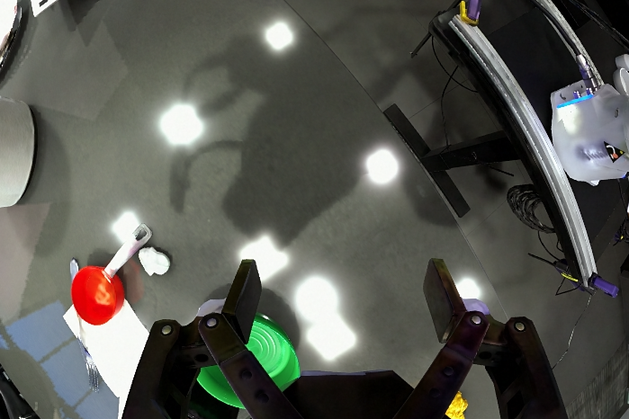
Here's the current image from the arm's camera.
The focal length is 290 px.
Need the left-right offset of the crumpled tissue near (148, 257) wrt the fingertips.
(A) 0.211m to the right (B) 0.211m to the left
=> (B) 0.211m to the left
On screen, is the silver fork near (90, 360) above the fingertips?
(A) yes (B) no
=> (B) no
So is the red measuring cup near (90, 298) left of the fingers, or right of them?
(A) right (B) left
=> (B) left
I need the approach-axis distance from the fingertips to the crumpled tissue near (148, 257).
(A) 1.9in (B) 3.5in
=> (B) 3.5in
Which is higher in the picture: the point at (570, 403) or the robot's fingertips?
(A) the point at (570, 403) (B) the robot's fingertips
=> (B) the robot's fingertips
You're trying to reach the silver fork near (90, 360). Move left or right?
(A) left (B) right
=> (A) left
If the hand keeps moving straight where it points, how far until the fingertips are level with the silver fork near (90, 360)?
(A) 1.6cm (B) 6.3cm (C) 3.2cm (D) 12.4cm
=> (A) 1.6cm
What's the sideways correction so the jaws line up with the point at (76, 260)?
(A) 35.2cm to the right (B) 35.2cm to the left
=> (B) 35.2cm to the left
